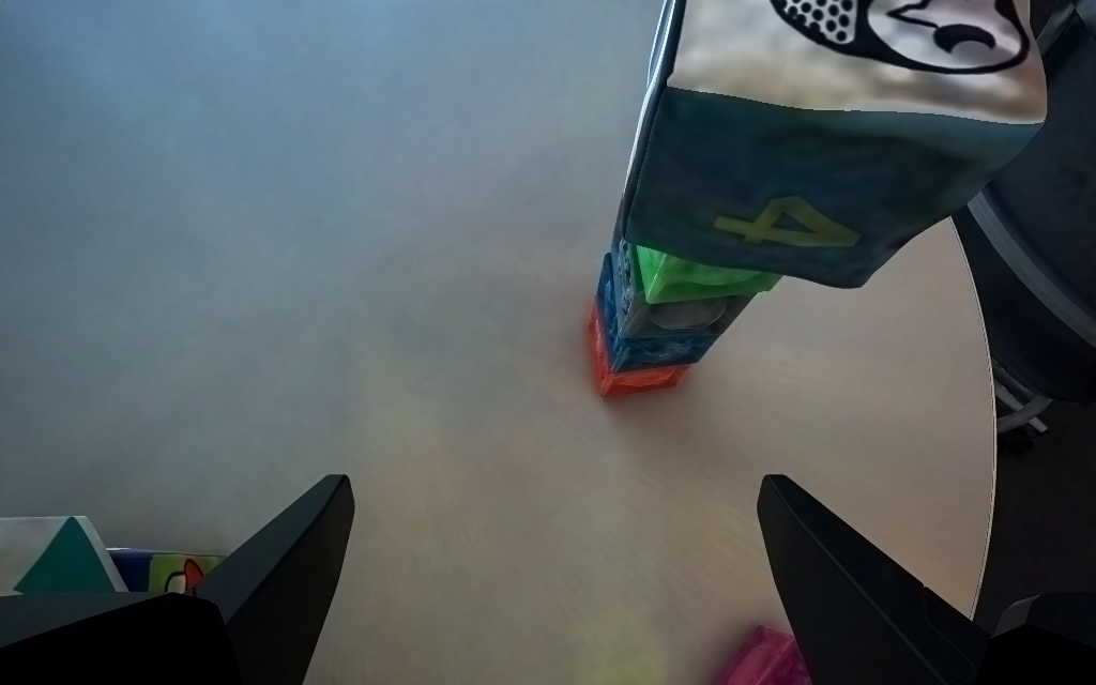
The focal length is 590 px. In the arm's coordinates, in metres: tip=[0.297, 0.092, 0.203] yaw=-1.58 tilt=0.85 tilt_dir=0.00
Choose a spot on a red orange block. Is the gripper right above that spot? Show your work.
Red orange block: pixel (666, 378)
Where the gripper would land: (552, 532)
Offset right in the picture ≈ 0.076 m
Offset up in the picture ≈ 0.097 m
Picture right, in the arm's axes = (cos(yaw), sin(yaw)) = (cos(-1.58), sin(-1.58)) = (-0.009, -1.000)
Picture up, in the arm's axes = (-sin(yaw), cos(yaw)) = (1.000, -0.009)
Move = offset right * picture right + offset up * picture up = 0.076 * (-0.009, -1.000) + 0.097 * (1.000, -0.009) = (0.096, -0.077) m
Goal = tip + move = (0.297, 0.092) + (0.096, -0.077) = (0.393, 0.015) m
Length of the move = sqrt(0.096^2 + (-0.077)^2) = 0.123 m
Lined up (within 0.02 m)? 0.123 >= 0.02, so no
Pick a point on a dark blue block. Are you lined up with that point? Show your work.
Dark blue block: pixel (675, 351)
Where the gripper would land: (552, 532)
Offset right in the picture ≈ 0.071 m
Offset up in the picture ≈ 0.097 m
Picture right, in the arm's axes = (cos(yaw), sin(yaw)) = (cos(-1.58), sin(-1.58)) = (-0.009, -1.000)
Picture up, in the arm's axes = (-sin(yaw), cos(yaw)) = (1.000, -0.009)
Move = offset right * picture right + offset up * picture up = 0.071 * (-0.009, -1.000) + 0.097 * (1.000, -0.009) = (0.096, -0.072) m
Goal = tip + move = (0.297, 0.092) + (0.096, -0.072) = (0.393, 0.020) m
Length of the move = sqrt(0.096^2 + (-0.072)^2) = 0.120 m
Lined up (within 0.02 m)? 0.120 >= 0.02, so no
